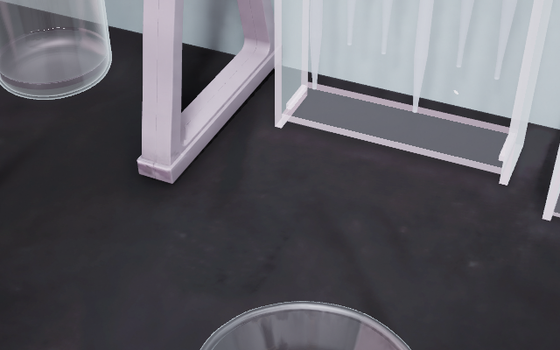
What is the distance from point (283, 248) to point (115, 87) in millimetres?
212

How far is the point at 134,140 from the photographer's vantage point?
56.7cm

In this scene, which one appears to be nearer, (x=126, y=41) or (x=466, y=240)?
(x=466, y=240)

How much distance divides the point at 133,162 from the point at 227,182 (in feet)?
0.216

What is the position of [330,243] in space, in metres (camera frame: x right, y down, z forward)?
(0.028, 0.039, 0.488)

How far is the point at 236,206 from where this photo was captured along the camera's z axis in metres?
0.513

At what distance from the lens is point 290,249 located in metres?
0.483

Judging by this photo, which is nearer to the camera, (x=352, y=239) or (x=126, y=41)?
(x=352, y=239)

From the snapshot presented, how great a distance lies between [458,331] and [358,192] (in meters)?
0.117

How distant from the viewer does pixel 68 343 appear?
42.7 cm

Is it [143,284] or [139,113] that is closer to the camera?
[143,284]

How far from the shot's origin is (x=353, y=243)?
48.8 centimetres

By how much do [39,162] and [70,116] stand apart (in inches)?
2.13

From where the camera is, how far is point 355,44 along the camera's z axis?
0.610 metres

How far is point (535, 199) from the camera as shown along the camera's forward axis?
519 millimetres

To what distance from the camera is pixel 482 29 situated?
563mm

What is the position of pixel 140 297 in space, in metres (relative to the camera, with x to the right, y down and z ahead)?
(-0.075, 0.065, 0.453)
